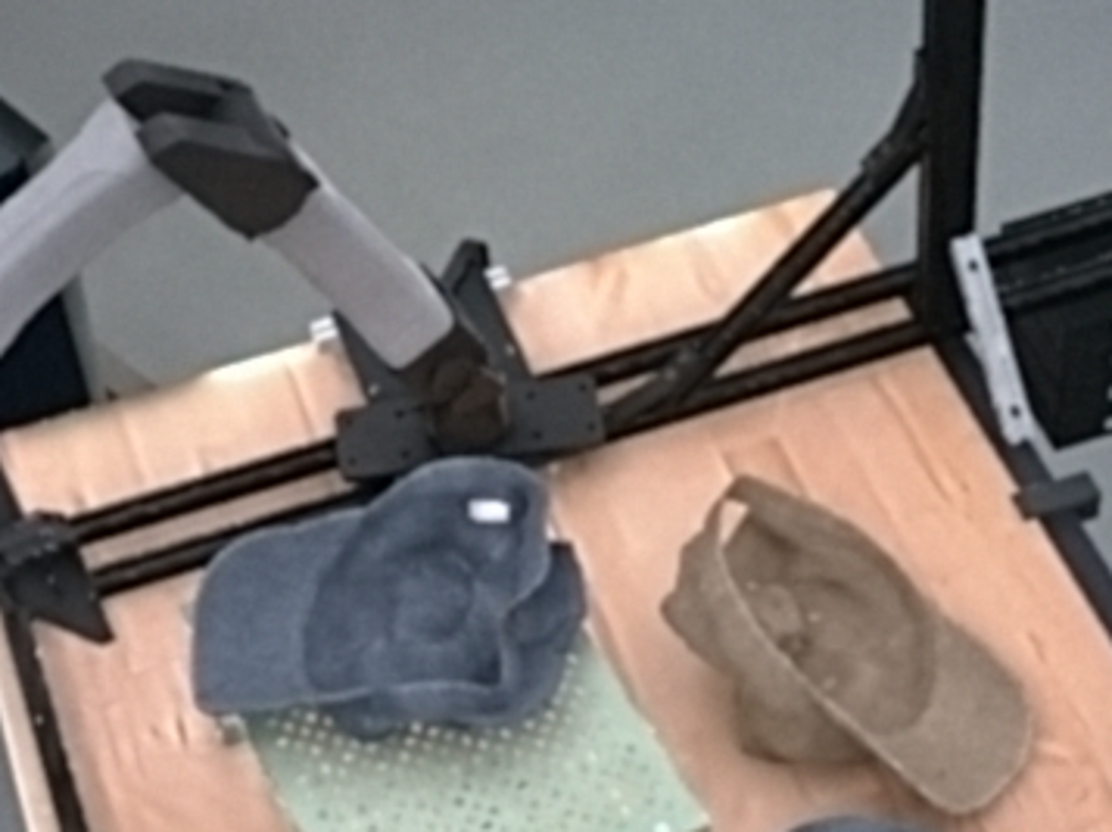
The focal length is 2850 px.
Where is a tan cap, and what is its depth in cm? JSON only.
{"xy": [876, 659], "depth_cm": 199.0}
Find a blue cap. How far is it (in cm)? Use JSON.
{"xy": [475, 556], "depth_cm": 189.8}
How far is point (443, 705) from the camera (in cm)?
177.4
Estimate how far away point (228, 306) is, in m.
3.484
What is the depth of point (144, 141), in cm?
177.6
